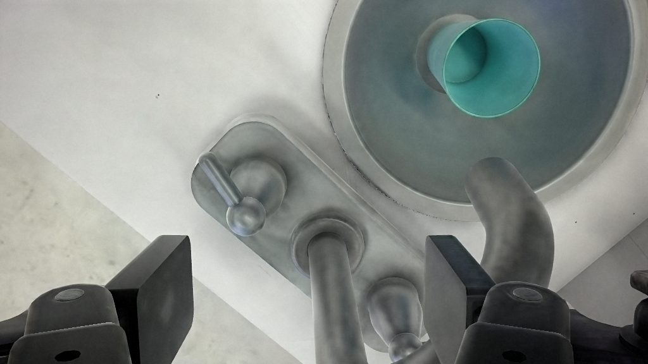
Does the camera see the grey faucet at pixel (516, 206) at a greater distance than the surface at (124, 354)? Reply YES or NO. YES.
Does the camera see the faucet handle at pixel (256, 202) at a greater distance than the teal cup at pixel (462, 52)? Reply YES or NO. NO.
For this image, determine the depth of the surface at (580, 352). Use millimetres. Approx. 82 mm.
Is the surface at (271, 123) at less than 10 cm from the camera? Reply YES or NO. NO.
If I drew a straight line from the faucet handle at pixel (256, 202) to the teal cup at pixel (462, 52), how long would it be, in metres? Approx. 0.172 m.
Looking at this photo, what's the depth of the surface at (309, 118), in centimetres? Approx. 29.6 cm.
